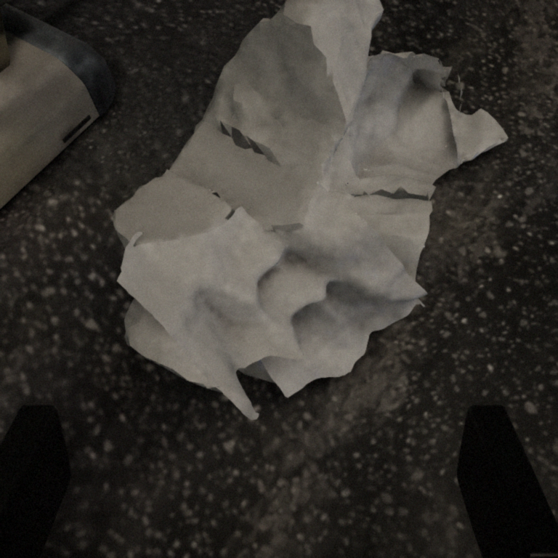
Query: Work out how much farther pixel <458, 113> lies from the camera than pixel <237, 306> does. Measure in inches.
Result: 3.8 inches
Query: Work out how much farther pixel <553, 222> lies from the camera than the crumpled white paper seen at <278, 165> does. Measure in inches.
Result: 2.4 inches
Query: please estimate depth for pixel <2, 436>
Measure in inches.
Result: 7.4 inches
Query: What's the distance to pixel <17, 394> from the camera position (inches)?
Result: 7.6 inches
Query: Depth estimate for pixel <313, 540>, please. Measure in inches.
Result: 7.0 inches
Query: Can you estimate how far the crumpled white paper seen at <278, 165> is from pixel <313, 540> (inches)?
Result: 4.1 inches
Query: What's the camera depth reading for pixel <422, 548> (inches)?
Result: 7.0 inches
